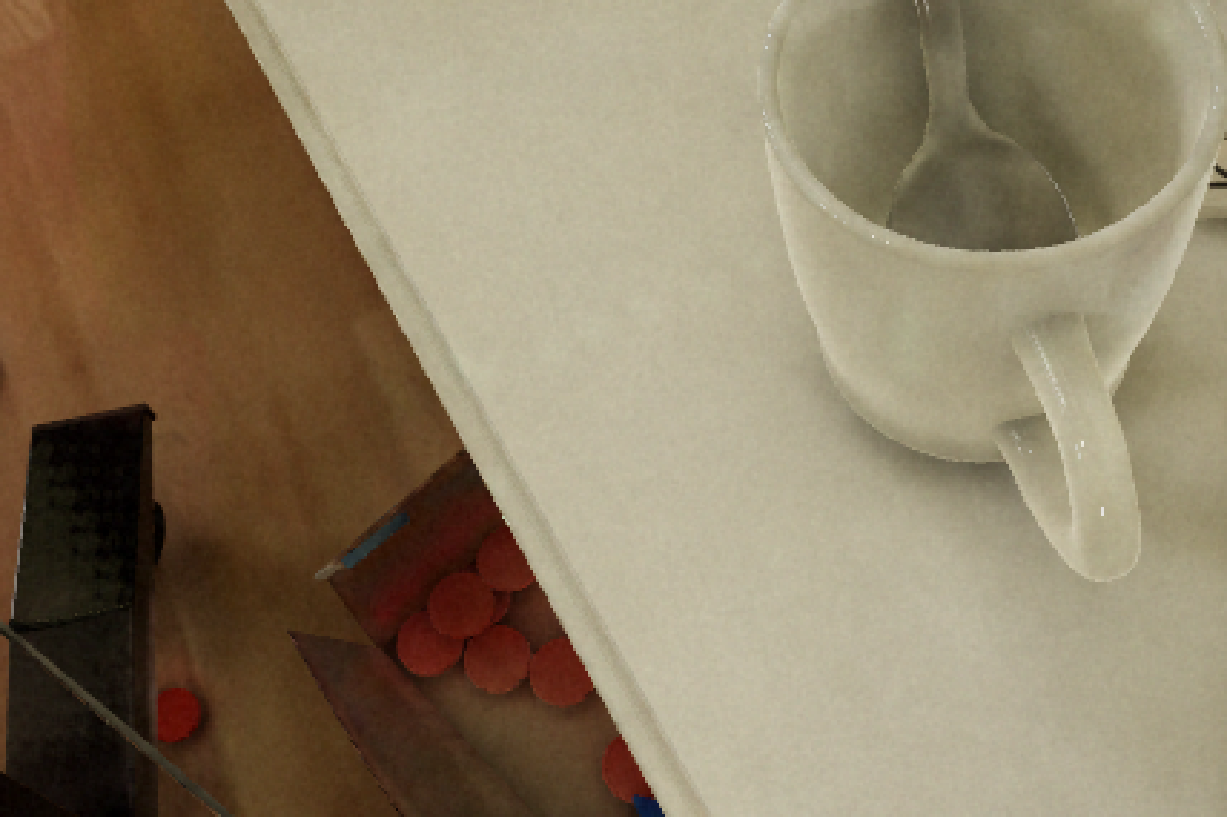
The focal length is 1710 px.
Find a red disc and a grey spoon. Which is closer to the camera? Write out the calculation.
Red disc: pixel (503, 660), depth ≈ 82.0 cm
Grey spoon: pixel (984, 213), depth ≈ 36.0 cm
Compare the depths: 36.0 < 82.0
Closer: grey spoon
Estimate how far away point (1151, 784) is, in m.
0.331
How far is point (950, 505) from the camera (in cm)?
36.6
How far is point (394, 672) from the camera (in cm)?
82.4
